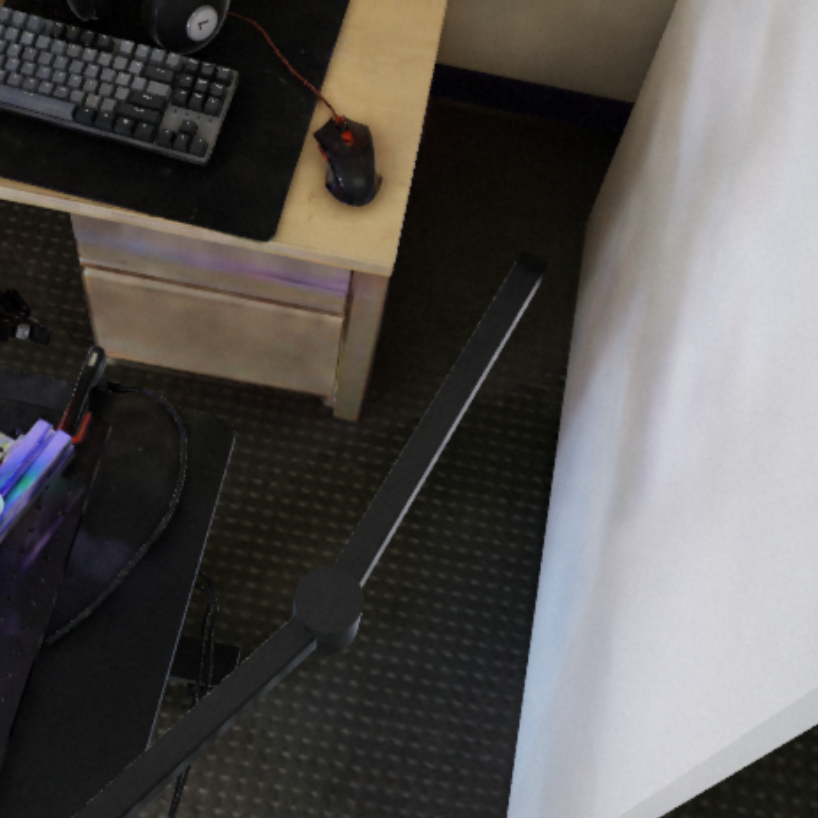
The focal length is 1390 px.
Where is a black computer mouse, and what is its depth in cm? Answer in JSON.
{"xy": [354, 143], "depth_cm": 163.7}
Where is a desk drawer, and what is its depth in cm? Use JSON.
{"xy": [237, 350], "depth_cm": 220.4}
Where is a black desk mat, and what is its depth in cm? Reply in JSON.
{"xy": [265, 103], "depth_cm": 169.0}
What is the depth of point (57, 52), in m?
1.646
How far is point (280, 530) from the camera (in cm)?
227.1
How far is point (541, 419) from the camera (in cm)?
241.0
